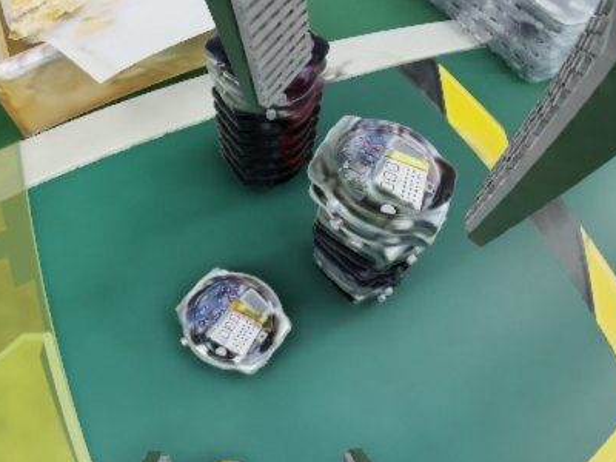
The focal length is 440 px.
- distance camera the silver housing at pixel (236, 338)
Give it in m. Use a full sentence.
- From where the picture was taken, the silver housing at pixel (236, 338) is about 0.182 m away.
- Check: the point at (185, 341) nearer than 0.3 m to camera?
- yep
- Which is closer: the point at (428, 399), the point at (584, 22)? Use a full sentence.
- Of the point at (428, 399) and the point at (584, 22), the shallower in depth is the point at (428, 399).
- What's the depth to the point at (188, 242), in m? Use a full sentence.
- The distance from the camera to the point at (188, 242) comes out to 0.214 m.
- Between the point at (465, 168) and the point at (237, 157), which is at greater depth? Use a full sentence.
- Depth comparison of the point at (465, 168) and the point at (237, 157): the farther is the point at (465, 168).
